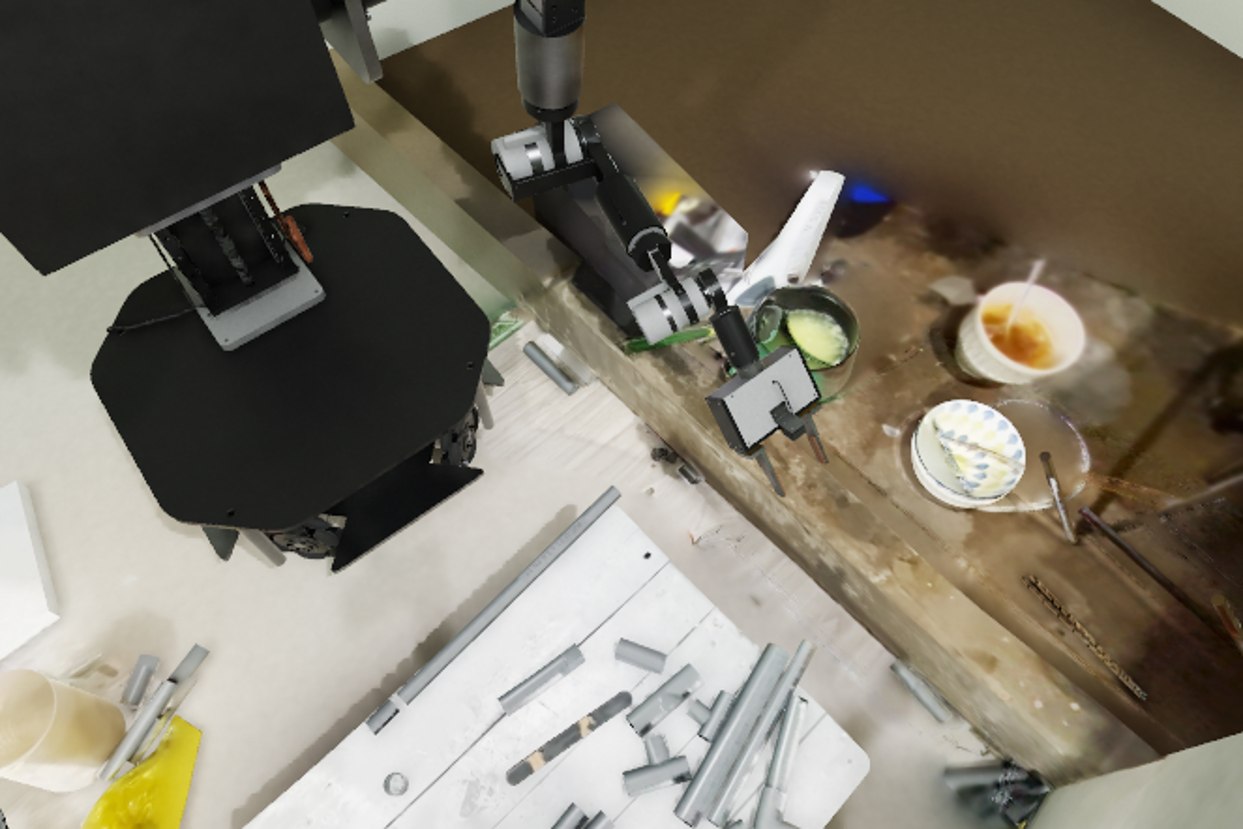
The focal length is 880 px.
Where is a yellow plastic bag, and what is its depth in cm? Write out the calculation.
Position in the image: (156, 784)
Edges: (129, 768), (181, 817)
Size in the image = sqrt((181 - 129)^2 + (817 - 768)^2) = 71 px
True size: about 10.8 cm
Depth = focal length * true size / size in the image = 880 * 10.8 / 71 = 133.9 cm
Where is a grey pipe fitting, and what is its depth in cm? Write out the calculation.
Position in the image: (685, 689)
Edges: (631, 728), (697, 672)
Size in the image = sqrt((697 - 631)^2 + (728 - 672)^2) = 87 px
True size: about 10.4 cm
Depth = focal length * true size / size in the image = 880 * 10.4 / 87 = 105.2 cm
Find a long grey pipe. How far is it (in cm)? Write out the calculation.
Position in the image: (462, 640)
Edges: (401, 699), (618, 490)
Size in the image = sqrt((618 - 401)^2 + (699 - 490)^2) = 301 px
True size: about 38.5 cm
Depth = focal length * true size / size in the image = 880 * 38.5 / 301 = 112.6 cm
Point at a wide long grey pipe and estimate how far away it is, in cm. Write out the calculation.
Position in the image: (773, 659)
Edges: (684, 821), (781, 647)
Size in the image = sqrt((781 - 684)^2 + (821 - 647)^2) = 199 px
True size: about 23.6 cm
Depth = focal length * true size / size in the image = 880 * 23.6 / 199 = 104.4 cm
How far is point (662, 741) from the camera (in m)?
1.07
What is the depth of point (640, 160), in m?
1.59
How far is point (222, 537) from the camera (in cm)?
137.4
